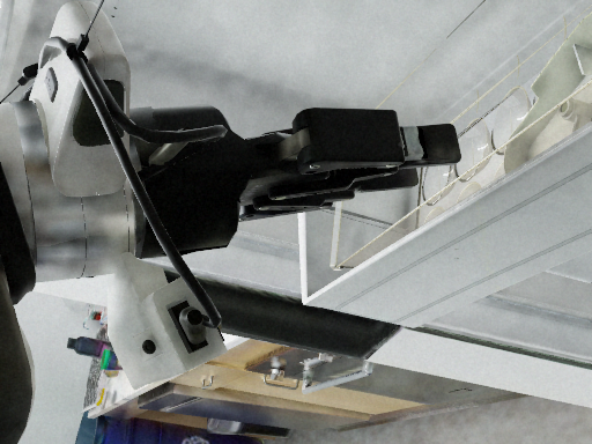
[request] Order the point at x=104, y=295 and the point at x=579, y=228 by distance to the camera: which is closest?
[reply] point at x=579, y=228
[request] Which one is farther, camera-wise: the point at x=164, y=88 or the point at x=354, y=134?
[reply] point at x=164, y=88
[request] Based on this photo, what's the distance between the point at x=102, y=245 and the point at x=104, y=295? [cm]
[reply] 108.4
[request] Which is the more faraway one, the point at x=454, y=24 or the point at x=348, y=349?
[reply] point at x=348, y=349
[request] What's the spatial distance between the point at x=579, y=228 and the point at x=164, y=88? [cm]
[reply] 36.4
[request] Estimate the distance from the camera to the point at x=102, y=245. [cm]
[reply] 49.4
